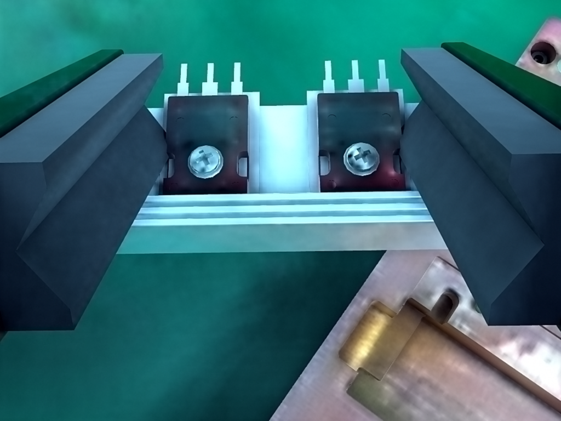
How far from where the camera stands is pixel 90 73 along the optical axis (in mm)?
95

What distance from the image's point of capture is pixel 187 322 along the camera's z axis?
0.192 meters

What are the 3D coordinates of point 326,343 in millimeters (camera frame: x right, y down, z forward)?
(11, 33, 151)

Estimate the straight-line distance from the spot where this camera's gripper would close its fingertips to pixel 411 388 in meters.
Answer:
0.088

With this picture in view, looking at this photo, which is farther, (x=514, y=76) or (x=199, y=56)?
(x=199, y=56)

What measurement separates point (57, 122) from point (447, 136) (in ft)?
0.191

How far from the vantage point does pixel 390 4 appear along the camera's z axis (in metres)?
0.220

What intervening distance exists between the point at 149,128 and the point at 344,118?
37mm

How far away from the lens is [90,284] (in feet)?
0.234

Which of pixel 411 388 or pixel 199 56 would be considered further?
pixel 199 56

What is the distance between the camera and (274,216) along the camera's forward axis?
0.111m

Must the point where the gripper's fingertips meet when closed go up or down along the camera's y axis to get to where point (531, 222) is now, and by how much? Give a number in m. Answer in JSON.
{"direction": "down", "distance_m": 0.023}

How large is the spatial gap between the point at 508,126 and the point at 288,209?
5.1 cm

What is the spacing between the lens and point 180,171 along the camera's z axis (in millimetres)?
115

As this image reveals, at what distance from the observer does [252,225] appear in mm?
109

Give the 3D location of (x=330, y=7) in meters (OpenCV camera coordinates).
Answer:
(0.018, -0.074, 0.221)

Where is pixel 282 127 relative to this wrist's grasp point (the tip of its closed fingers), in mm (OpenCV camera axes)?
(0, 5, 4)

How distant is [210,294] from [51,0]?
12.5 cm

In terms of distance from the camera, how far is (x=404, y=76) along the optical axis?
0.697ft

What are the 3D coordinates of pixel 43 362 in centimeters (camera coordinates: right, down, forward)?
(-7.4, 4.7, 19.0)

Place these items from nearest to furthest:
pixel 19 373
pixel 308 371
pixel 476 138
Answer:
1. pixel 476 138
2. pixel 308 371
3. pixel 19 373

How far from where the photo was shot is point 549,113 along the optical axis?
0.067m

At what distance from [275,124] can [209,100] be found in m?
0.014

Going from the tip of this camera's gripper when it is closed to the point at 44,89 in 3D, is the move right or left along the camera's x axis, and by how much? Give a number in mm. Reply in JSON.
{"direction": "left", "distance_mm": 33}

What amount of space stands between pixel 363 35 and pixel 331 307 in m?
0.097

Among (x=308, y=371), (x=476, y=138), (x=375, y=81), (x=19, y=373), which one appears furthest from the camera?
(x=375, y=81)
